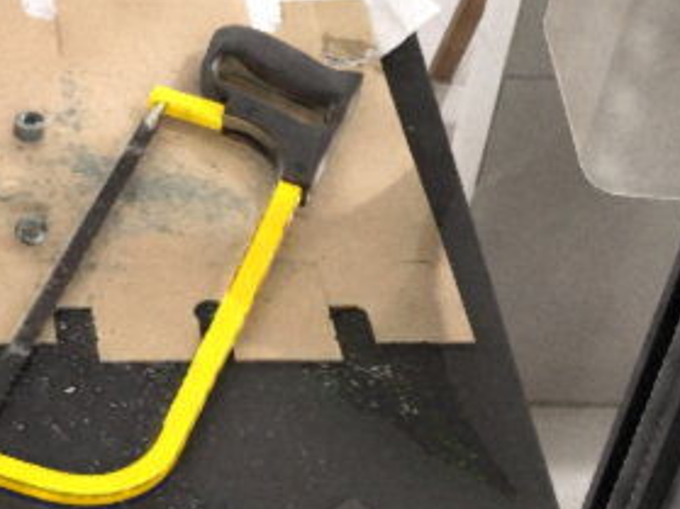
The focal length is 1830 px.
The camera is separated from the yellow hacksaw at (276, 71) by 121.0 centimeters.
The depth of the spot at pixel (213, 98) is 118.8 centimeters.
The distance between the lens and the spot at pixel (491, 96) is 181.3 centimeters.
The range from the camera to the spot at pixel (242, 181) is 114.7 centimeters.
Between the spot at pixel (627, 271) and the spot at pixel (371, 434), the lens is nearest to the spot at pixel (371, 434).
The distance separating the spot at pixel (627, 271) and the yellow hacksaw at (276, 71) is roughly 83.6 centimeters.
